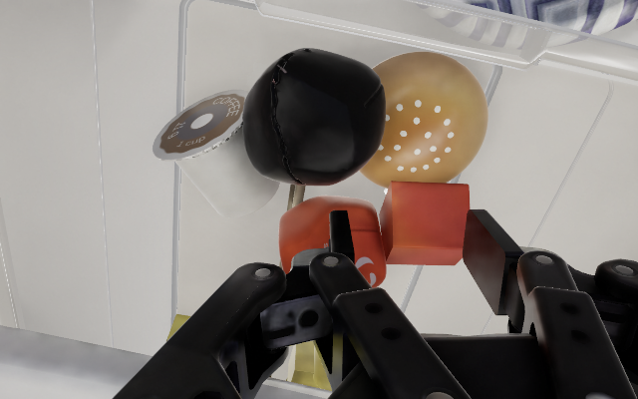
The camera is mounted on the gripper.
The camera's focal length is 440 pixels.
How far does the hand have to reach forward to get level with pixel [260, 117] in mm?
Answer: 10 millimetres
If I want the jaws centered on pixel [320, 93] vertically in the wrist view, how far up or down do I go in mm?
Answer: Up 51 millimetres
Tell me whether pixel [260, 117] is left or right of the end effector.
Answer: Left
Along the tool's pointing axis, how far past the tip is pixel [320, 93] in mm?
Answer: 6 millimetres
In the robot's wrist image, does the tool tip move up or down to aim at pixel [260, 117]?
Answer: Up
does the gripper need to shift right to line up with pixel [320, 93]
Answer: Nope
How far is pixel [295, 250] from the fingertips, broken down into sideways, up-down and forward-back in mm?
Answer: Left 44 millimetres; down 26 millimetres; forward 32 millimetres
